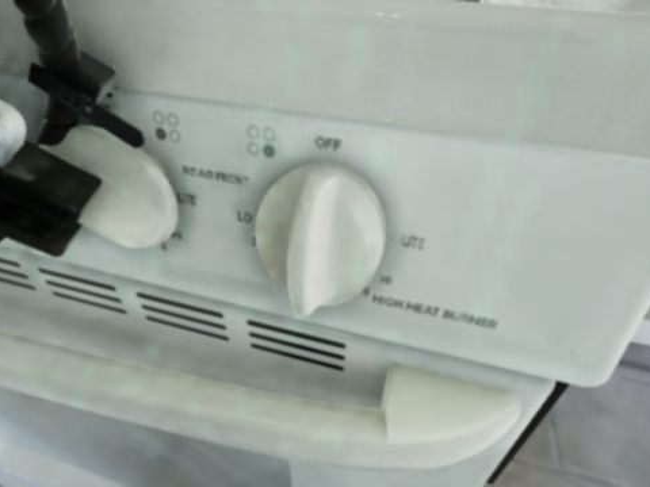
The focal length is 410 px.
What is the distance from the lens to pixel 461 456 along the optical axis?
0.173 meters

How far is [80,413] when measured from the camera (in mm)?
355

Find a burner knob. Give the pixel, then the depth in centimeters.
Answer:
[312,229], 13.0 centimeters

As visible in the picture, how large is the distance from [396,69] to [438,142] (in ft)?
0.087

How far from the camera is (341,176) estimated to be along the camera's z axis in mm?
138

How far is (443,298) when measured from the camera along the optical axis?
15.9 cm

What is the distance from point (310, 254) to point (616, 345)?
0.383ft

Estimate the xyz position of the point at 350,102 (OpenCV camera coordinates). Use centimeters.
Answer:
(0.8, -4.5, 13.2)

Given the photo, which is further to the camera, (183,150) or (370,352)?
(370,352)

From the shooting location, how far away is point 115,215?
0.512 ft

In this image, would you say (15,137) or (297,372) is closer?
(15,137)

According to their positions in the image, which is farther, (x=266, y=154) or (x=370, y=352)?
(x=370, y=352)

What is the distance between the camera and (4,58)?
0.159 m

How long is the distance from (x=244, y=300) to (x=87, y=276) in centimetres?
9.0

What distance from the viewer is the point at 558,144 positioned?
121mm

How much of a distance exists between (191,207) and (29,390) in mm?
122

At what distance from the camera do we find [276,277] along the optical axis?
6.46 inches

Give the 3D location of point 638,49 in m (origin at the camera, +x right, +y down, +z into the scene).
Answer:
(0.080, -0.050, 0.106)
